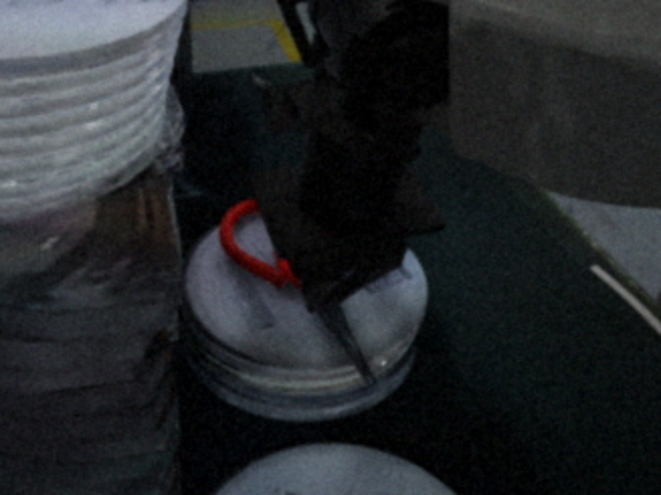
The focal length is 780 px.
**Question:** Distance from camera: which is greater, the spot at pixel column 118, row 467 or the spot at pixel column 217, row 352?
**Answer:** the spot at pixel column 217, row 352

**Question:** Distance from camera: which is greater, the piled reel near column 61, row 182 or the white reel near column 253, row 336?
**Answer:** the white reel

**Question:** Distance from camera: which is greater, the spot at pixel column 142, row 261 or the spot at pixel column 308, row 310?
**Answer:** the spot at pixel column 308, row 310

